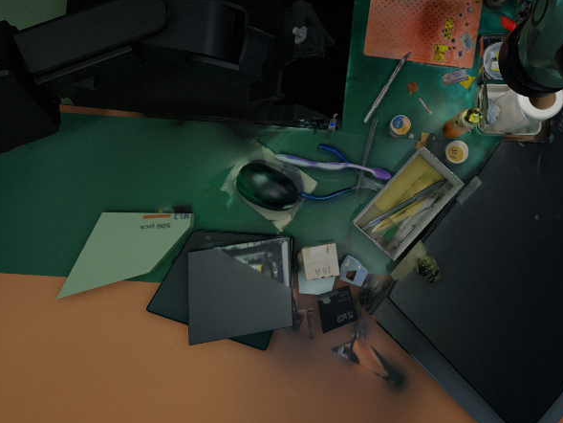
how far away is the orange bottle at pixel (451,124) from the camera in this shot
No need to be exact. Its depth is about 63 centimetres.
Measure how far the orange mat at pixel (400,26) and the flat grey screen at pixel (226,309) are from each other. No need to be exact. Somewhere around 53 centimetres.
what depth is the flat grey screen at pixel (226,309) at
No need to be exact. Somewhere near 68 centimetres.
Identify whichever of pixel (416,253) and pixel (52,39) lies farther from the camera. Pixel (416,253), by depth.
